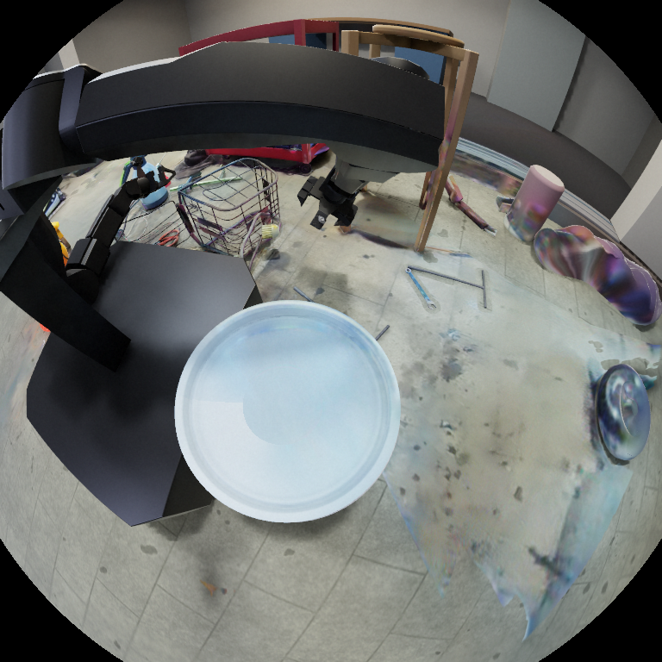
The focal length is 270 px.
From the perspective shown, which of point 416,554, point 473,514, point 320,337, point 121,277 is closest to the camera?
point 320,337

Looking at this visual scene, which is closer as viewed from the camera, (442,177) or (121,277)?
(121,277)

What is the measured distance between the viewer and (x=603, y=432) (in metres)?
0.530

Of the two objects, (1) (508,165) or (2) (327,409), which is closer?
(2) (327,409)

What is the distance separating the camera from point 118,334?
1.404ft

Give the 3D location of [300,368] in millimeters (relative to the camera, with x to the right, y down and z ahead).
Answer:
(-40, 49, 350)

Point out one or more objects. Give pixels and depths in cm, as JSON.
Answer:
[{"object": "wooden stool", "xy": [459, 108], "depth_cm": 42.7}, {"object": "wire basket", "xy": [267, 230], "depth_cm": 77.0}]

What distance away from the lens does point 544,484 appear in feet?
1.683

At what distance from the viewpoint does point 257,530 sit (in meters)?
0.500

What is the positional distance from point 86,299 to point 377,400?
2.364 ft

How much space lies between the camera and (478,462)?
22.41 inches

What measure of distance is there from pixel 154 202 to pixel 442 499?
64.47 inches

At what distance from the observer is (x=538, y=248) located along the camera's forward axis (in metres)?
0.842

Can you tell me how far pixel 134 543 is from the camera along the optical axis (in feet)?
1.436

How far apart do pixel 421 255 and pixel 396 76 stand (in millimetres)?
776

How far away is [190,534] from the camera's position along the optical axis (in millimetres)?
477

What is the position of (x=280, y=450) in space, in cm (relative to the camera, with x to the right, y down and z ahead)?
(-6.1, 14.5, 30.1)

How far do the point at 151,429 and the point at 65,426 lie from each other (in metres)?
0.278
